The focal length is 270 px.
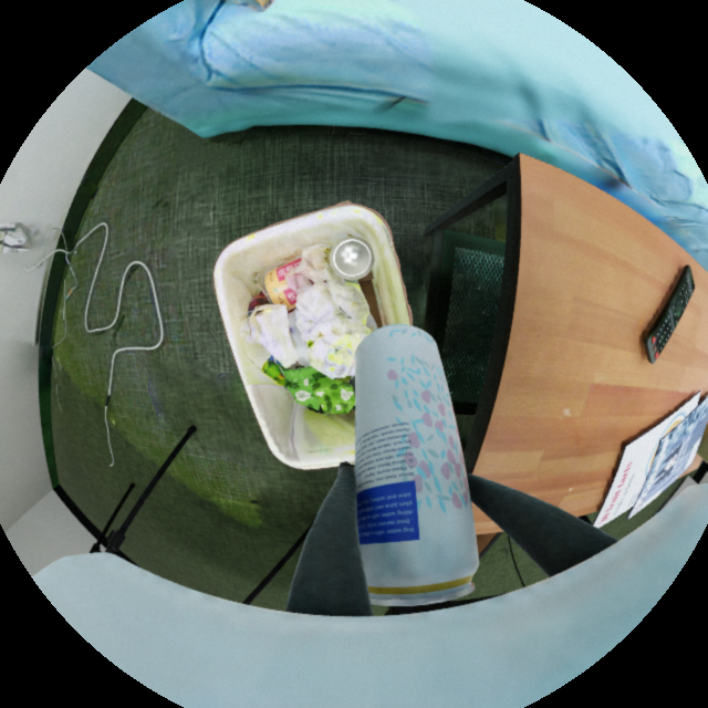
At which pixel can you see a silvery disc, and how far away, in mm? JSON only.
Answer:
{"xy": [353, 260], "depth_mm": 342}

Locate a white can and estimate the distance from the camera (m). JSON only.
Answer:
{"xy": [414, 548], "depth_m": 0.080}

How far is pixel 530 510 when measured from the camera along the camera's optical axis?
0.073 meters

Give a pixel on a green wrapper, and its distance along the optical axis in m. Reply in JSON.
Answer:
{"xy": [305, 381], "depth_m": 0.419}

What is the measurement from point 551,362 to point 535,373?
0.071ft

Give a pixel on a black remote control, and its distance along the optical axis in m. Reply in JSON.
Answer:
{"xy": [657, 332], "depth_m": 0.179}

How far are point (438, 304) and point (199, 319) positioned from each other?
665 millimetres

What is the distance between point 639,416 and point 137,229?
134.2cm

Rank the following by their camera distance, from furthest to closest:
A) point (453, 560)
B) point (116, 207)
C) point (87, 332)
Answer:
point (87, 332) > point (116, 207) > point (453, 560)

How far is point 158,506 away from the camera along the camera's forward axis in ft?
3.345

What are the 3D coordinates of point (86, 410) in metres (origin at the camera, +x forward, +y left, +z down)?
(0.902, 1.403, 0.299)

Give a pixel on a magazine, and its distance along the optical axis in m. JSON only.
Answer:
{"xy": [632, 462], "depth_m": 0.238}

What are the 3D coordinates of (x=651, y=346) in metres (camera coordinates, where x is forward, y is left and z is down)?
(0.187, -0.365, -0.009)

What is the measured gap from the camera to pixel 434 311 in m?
0.541

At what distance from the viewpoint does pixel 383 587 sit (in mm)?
75

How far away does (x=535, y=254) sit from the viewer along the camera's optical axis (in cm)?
19.7

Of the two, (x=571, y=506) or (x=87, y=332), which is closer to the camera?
(x=571, y=506)

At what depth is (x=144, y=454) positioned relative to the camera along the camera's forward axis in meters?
0.912

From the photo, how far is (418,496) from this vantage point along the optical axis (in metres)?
0.094

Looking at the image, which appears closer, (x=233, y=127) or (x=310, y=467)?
(x=310, y=467)

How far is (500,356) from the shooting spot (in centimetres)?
23.5

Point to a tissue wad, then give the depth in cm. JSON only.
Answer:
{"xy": [266, 316], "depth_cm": 34.2}

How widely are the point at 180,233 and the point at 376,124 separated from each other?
2.063 feet
